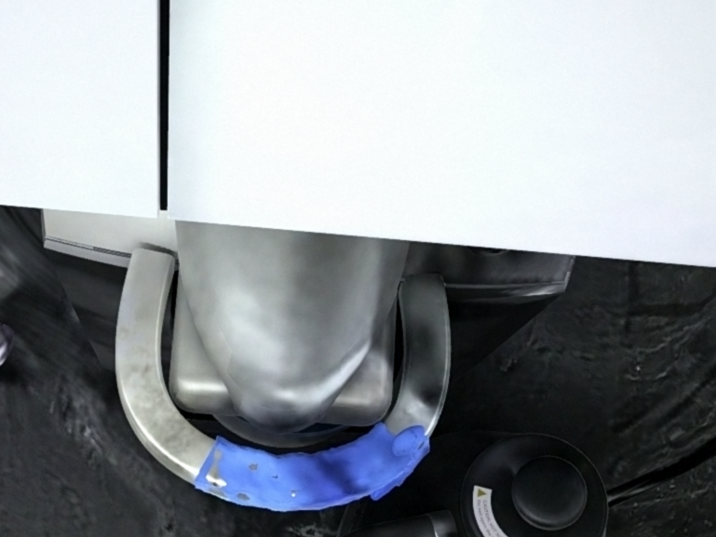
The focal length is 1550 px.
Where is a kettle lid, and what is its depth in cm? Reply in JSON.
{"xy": [538, 487], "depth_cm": 75.0}
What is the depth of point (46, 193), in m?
0.519
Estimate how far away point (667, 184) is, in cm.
47.6
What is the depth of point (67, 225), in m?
0.730
